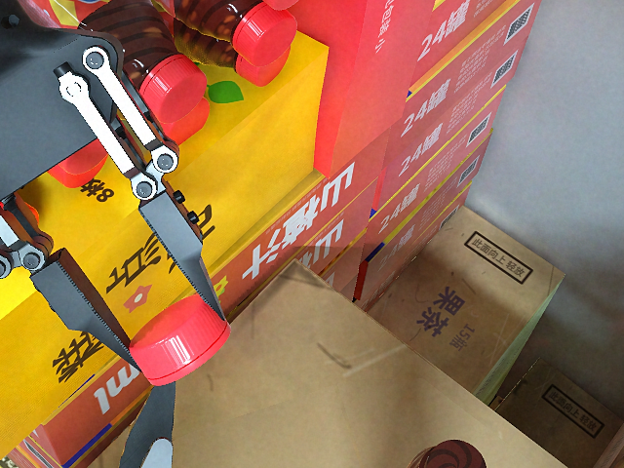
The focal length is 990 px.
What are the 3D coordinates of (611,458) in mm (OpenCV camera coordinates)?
(373, 280, 1229)

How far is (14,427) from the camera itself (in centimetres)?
67.0

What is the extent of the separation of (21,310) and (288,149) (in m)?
0.264

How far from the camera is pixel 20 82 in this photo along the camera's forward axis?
1.182 ft

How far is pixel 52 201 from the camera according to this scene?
2.047 feet

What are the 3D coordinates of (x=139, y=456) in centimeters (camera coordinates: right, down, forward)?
(-7.9, 10.3, 45.6)

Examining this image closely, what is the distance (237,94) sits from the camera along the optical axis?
0.674 meters

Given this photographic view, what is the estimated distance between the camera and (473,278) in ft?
4.303

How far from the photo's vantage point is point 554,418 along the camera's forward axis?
1.449 meters

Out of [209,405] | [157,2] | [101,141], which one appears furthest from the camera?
[209,405]

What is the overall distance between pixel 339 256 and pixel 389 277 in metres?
0.281

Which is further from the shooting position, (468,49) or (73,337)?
(468,49)

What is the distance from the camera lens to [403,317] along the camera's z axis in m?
1.274

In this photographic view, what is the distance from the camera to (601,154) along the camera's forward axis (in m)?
1.152

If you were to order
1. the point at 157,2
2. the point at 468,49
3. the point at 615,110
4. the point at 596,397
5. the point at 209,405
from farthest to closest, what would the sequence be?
the point at 596,397, the point at 615,110, the point at 468,49, the point at 209,405, the point at 157,2

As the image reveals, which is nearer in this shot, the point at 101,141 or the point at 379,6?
the point at 101,141

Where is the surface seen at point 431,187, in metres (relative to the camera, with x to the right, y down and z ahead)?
(0.143, -0.055, 1.180)

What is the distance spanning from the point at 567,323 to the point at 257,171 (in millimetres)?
811

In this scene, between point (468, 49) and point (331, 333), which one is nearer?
point (331, 333)

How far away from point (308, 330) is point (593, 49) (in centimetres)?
47.6

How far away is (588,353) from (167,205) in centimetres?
116.9

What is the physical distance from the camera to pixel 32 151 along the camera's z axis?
0.367m

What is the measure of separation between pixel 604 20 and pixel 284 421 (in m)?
0.548
